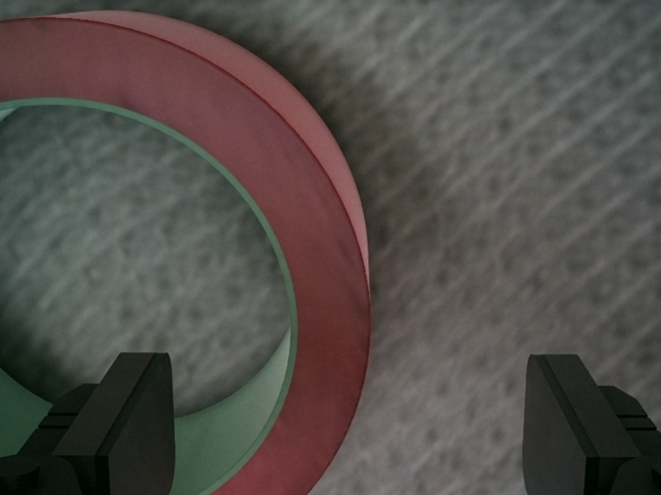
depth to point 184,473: 8 inches.
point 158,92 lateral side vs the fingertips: Left.
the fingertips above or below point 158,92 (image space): Below.
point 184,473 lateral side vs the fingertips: Left.
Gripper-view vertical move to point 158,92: Up.
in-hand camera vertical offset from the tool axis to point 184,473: Down 1 inch.
